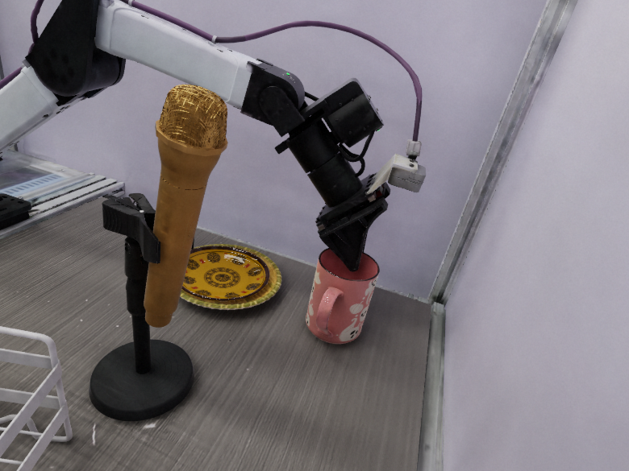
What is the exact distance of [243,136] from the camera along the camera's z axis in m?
0.787

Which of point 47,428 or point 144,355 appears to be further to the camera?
point 144,355

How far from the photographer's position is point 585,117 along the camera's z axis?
371mm

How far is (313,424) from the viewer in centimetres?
45.3

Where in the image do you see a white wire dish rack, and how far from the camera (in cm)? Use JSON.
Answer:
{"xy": [45, 438], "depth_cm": 34.0}

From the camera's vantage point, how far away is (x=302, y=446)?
1.403ft

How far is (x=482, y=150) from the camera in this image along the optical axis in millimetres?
666

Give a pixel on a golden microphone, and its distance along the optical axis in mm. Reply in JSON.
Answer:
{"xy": [192, 143], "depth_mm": 272}

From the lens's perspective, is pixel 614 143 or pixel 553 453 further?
pixel 614 143

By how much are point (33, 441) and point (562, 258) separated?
51.3 cm

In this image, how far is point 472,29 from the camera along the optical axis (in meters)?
0.603

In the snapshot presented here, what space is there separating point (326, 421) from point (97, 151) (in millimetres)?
782

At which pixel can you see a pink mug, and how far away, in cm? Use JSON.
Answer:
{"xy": [333, 314], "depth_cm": 54.5}

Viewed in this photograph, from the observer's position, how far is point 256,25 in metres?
0.696

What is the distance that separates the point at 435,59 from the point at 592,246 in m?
0.454

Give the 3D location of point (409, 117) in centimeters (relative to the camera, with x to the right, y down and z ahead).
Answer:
(16.2, -19.9, 68.0)

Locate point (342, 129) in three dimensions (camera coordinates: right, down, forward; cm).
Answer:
(3.5, -13.0, 49.4)

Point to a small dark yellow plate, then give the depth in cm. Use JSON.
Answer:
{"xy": [210, 268], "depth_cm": 66.0}

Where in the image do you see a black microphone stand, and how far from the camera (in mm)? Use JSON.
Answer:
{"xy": [128, 395], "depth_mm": 428}

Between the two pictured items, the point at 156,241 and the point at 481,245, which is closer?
the point at 156,241

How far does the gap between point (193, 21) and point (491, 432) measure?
77.0cm

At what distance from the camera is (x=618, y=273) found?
0.780ft
